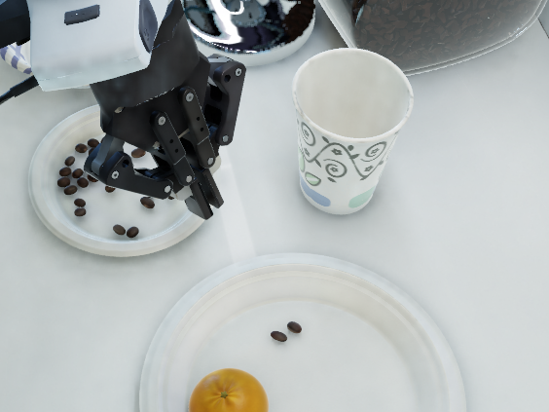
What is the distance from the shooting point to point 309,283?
2.617 feet

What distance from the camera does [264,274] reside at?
793mm

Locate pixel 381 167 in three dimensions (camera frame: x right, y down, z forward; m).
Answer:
(0.081, -0.030, 0.803)

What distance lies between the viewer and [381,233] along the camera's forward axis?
84.0 centimetres

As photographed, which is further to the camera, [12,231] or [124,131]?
[12,231]

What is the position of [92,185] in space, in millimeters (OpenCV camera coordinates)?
(-147, -16, 849)

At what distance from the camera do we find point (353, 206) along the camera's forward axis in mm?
840

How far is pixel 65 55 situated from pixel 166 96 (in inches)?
4.88

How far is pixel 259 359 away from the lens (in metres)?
0.771

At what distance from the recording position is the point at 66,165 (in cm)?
85.4

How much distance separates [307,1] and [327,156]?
23.4cm

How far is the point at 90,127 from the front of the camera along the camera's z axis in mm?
873

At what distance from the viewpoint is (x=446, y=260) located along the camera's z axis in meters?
0.830

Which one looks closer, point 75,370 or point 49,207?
point 75,370

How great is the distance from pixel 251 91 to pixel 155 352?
0.269m

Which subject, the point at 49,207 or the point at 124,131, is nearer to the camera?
the point at 124,131

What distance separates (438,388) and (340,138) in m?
0.187
